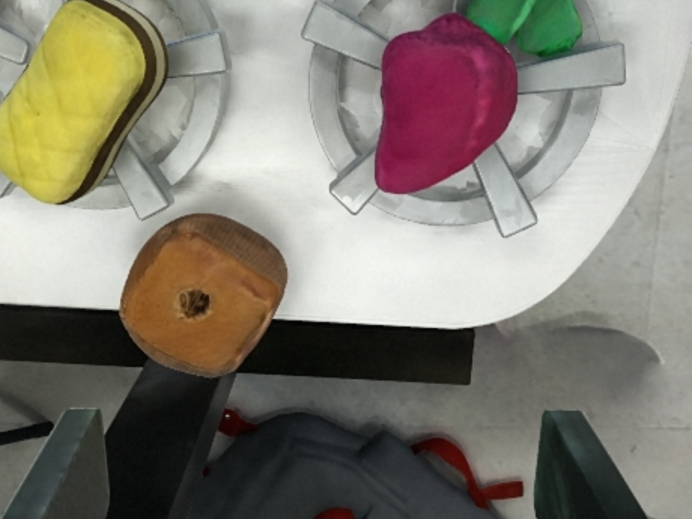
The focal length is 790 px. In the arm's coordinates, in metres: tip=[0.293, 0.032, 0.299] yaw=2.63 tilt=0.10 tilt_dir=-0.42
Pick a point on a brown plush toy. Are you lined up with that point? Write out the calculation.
Brown plush toy: pixel (239, 276)
Where the gripper would land: (362, 160)
Offset right in the image ≈ -0.052 m
Offset up in the image ≈ -0.046 m
Image right, in the arm's axes = (cos(yaw), sin(yaw)) = (cos(2.63), sin(2.63)) = (-0.872, 0.490)
Image up, in the arm's axes = (-sin(yaw), cos(yaw)) = (-0.490, -0.872)
Move = offset right · image right + offset up · image up = -0.052 · (-0.872, 0.490) + (-0.046) · (-0.490, -0.872) = (0.068, 0.015) m
Goal = tip + move = (0.293, 0.032) + (0.068, 0.015) = (0.361, 0.047) m
Distance to move = √(0.068² + 0.015²) = 0.070 m
Lined up (within 0.02 m)? 0.070 ≥ 0.02, so no
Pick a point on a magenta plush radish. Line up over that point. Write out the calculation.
Magenta plush radish: pixel (455, 63)
Where the gripper would land: (362, 160)
Offset right in the image ≈ 0.036 m
Offset up in the image ≈ 0.046 m
Image right, in the arm's axes = (cos(yaw), sin(yaw)) = (cos(2.63), sin(2.63)) = (-0.872, 0.490)
Image up, in the arm's axes = (-sin(yaw), cos(yaw)) = (-0.490, -0.872)
Move = offset right · image right + offset up · image up = 0.036 · (-0.872, 0.490) + 0.046 · (-0.490, -0.872) = (-0.054, -0.022) m
Goal = tip + move = (0.293, 0.032) + (-0.054, -0.022) = (0.239, 0.010) m
Distance to move = √((-0.054)² + (-0.022)²) = 0.058 m
Lined up before moving (within 0.02 m)? 0.058 ≥ 0.02, so no
